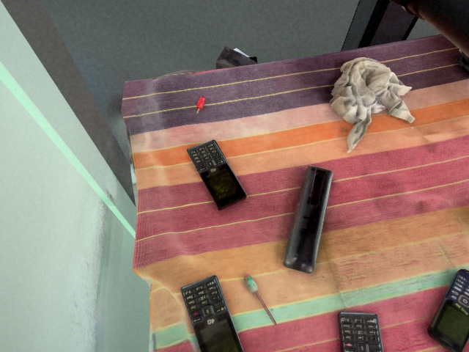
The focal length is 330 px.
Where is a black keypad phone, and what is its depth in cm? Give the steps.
Location: (204, 317)
Edge pixels: (192, 326), (230, 313)
Size in the image = sqrt((230 - 192)^2 + (326 - 313)^2) = 40 px
Physical size ≈ 5.2 cm
Distance from the camera = focal length * physical size / size in the image = 330 * 5.2 / 40 = 42.9 cm
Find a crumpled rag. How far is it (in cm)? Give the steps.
Location: (353, 97)
Edge pixels: (335, 111), (405, 86)
Size in the image = sqrt((405 - 335)^2 + (111 - 86)^2) = 74 px
Physical size ≈ 14.6 cm
Distance from the camera = focal length * physical size / size in the image = 330 * 14.6 / 74 = 65.1 cm
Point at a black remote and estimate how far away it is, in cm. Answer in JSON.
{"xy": [304, 257], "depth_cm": 47.9}
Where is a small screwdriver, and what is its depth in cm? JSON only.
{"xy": [251, 283], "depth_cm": 46.5}
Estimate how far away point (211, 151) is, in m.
0.565
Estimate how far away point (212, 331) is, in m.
0.434
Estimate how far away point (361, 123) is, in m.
0.605
